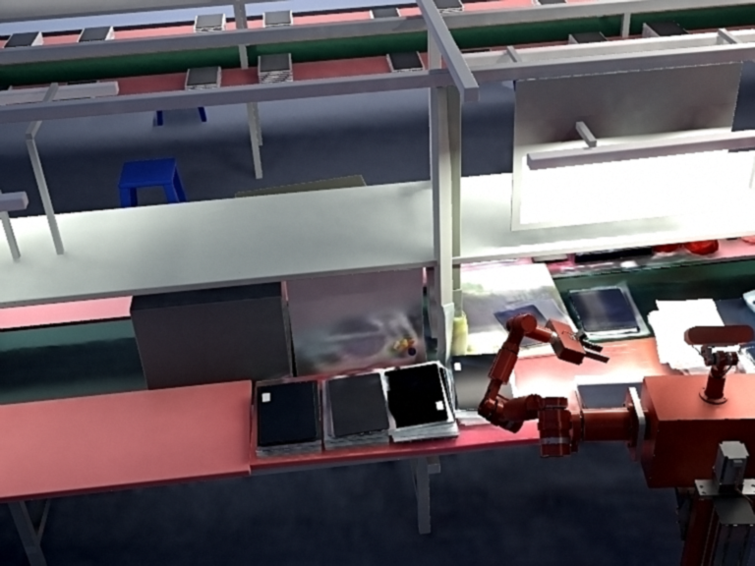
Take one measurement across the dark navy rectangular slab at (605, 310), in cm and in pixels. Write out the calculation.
Real size ≈ 19.6 cm
Opposite edges: (577, 313), (629, 308)
Size in the image = √((629 - 577)² + (313 - 308)²) = 52 px
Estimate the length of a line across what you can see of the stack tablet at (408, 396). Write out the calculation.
Real size ≈ 18.4 cm
Opposite edges: (387, 400), (444, 390)
Size in the image = √((444 - 387)² + (400 - 390)²) = 58 px
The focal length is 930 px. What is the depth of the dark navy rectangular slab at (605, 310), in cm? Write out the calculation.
Distance from the camera = focal length × real size / size in the image = 930 × 19.6 / 52 = 350.5 cm
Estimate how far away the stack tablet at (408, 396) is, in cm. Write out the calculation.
Distance from the camera = focal length × real size / size in the image = 930 × 18.4 / 58 = 295.0 cm
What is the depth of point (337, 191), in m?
3.397
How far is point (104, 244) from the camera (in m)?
3.154
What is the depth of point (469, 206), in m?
3.248
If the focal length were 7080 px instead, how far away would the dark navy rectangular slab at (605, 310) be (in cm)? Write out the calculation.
Distance from the camera = focal length × real size / size in the image = 7080 × 19.6 / 52 = 2668.6 cm
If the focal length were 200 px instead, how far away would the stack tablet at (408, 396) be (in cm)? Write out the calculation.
Distance from the camera = focal length × real size / size in the image = 200 × 18.4 / 58 = 63.4 cm
